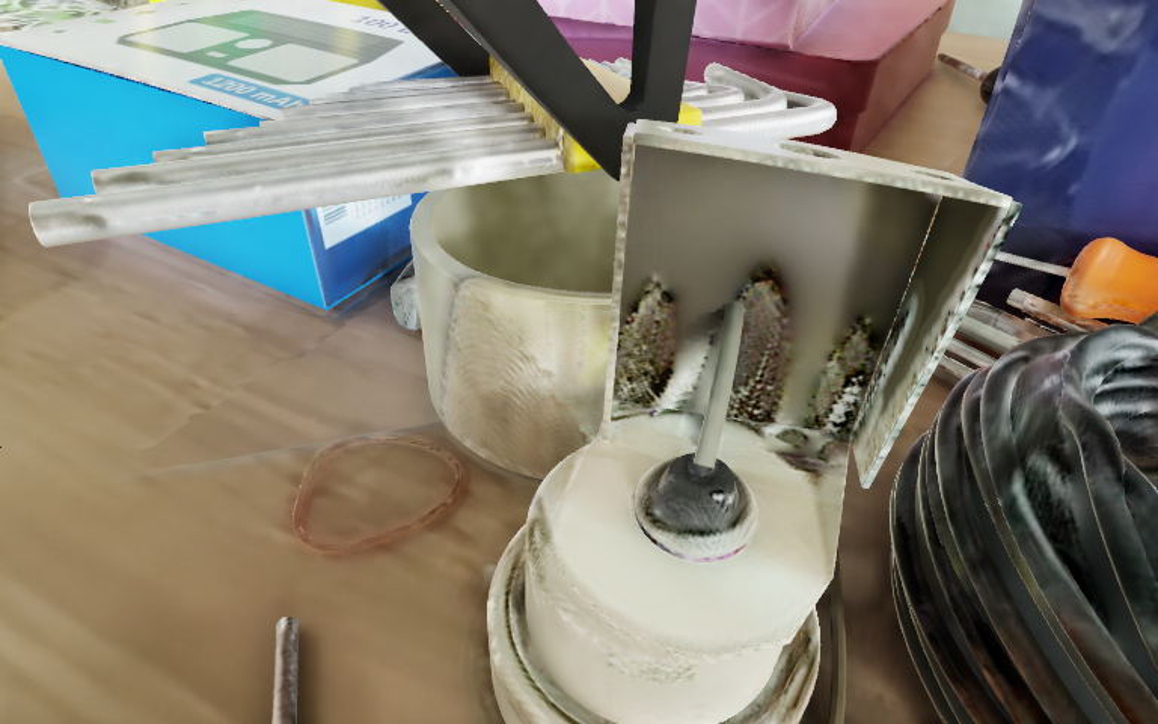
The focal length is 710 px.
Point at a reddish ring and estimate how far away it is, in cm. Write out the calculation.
Location: (456, 463)
Edges: (292, 513), (455, 459)
Size in the image = sqrt((455 - 292)**2 + (513 - 459)**2) = 172 px
Physical size ~ 3.7 cm
Distance = focal length * physical size / size in the image = 710 * 3.7 / 172 = 15.3 cm
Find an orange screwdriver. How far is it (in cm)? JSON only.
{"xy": [1104, 279], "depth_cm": 18.0}
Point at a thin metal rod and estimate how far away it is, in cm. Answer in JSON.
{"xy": [284, 637], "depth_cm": 12.7}
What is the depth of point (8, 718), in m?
0.12
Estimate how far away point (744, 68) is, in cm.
31.6
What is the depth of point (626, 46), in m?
0.34
